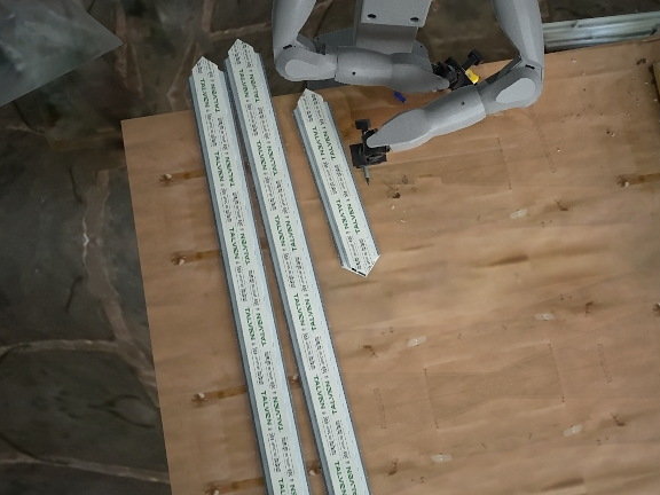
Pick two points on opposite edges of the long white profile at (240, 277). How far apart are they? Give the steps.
True span ~ 12.1 cm
Edges: (225, 281), (266, 273)
Span in pixels = sqrt((266 - 225)**2 + (281 - 273)**2) = 42 px
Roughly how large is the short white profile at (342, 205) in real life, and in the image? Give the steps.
True span ~ 61.0 cm
Edges: (304, 91), (366, 277)
Span in pixels = sqrt((366 - 304)**2 + (277 - 91)**2) = 196 px
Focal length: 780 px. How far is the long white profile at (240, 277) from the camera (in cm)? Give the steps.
Distance from the camera = focal length * true span / span in pixels = 780 * 12.1 / 42 = 224.7 cm
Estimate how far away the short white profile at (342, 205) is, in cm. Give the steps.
Distance from the camera = focal length * true span / span in pixels = 780 * 61.0 / 196 = 242.8 cm
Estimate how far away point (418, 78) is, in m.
2.223
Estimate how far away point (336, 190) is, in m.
2.335
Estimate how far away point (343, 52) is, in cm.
218.5
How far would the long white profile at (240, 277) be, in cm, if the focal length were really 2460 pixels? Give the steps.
Distance from the camera = focal length * true span / span in pixels = 2460 * 12.1 / 42 = 708.7 cm
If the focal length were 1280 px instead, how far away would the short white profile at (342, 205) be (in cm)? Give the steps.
Distance from the camera = focal length * true span / span in pixels = 1280 * 61.0 / 196 = 398.4 cm
